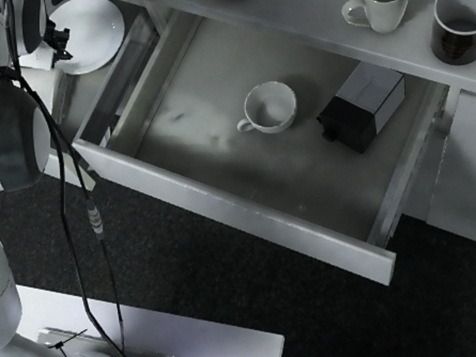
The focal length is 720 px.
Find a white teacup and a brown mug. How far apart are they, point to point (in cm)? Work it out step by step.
White teacup: at (273, 113), depth ≈ 139.2 cm
Brown mug: at (453, 45), depth ≈ 108.0 cm
Offset in the image plane ≈ 24.2 cm
Depth offset = 139.2 - 108.0 = 31.2 cm
Straight-line distance = √(offset in the image plane² + depth offset²) = √(24.2² + 31.2²) = 39.5 cm
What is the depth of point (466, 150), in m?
1.354
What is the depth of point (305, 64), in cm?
142.2
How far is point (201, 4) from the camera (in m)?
1.280
